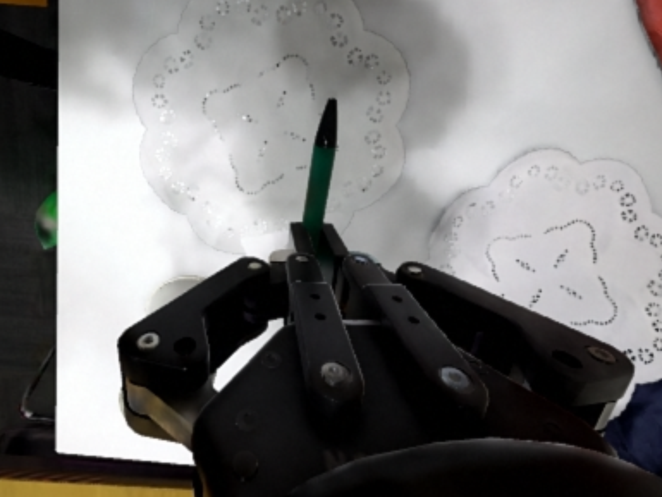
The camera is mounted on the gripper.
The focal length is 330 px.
- How far back from the lens is the green pen at (325, 147)? Tell me briefly.
- 135 millimetres from the camera.
- how much deeper in the frame is the spot at pixel (604, 42) than the spot at pixel (73, 109)
Answer in a sentence.
- The spot at pixel (604, 42) is farther by 108 millimetres.
- Is the spot at pixel (511, 239) in front of the white paper doily at (229, 64), as seen from the camera? Return a boolean.
- False
- The spot at pixel (465, 98) is how far from the camera? Tell me briefly.
- Close to 318 millimetres.
